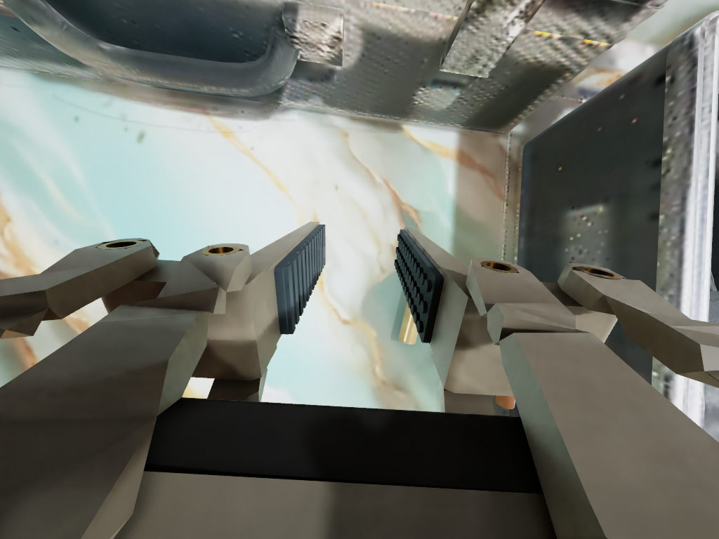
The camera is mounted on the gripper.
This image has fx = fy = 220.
To be in line with the point at x=572, y=242, the fingertips should slide 14.3 centimetres right.
In gripper coordinates, the vertical delta from the gripper's pointing axis to the point at x=649, y=226 is 0.7 centimetres up.
To bring the tool in line with the point at x=628, y=102, nudge it right.
Aligning the TCP with the point at x=649, y=226 requires a shift to the right.
From the hand camera's perspective, the point at x=628, y=102 is offset from the gripper centerline by 6.9 centimetres up.
Counting only the direction the gripper points, the point at x=628, y=102 is ahead of the jaw tips by 5.5 centimetres.
